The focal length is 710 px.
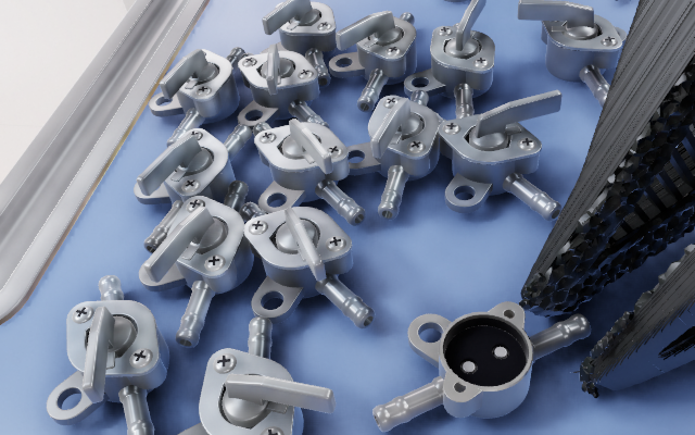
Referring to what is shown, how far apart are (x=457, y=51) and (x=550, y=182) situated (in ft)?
0.183

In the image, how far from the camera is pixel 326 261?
183 mm

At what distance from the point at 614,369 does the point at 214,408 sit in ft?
0.283

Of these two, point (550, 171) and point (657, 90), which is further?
point (550, 171)

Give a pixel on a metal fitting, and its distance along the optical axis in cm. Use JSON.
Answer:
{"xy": [484, 348], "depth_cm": 16.5}

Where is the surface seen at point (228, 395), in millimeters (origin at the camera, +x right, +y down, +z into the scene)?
(-26, 39, 155)

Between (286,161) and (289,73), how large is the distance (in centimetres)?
4.5

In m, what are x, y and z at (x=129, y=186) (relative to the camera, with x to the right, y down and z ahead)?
(-0.071, -0.010, 0.233)

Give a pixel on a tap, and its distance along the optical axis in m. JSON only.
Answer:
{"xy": [464, 73], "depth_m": 0.236}

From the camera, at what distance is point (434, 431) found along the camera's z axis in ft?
0.536

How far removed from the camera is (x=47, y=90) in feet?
5.489

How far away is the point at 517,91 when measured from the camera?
0.245 meters

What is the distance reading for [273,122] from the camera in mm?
248

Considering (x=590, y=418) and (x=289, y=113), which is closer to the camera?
(x=590, y=418)

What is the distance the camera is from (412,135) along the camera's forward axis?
213mm

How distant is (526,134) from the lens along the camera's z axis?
8.14 inches

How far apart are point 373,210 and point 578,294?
0.214 ft

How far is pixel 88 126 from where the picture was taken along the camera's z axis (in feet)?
0.867

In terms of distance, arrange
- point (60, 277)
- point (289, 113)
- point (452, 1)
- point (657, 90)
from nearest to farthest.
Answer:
point (657, 90), point (60, 277), point (289, 113), point (452, 1)
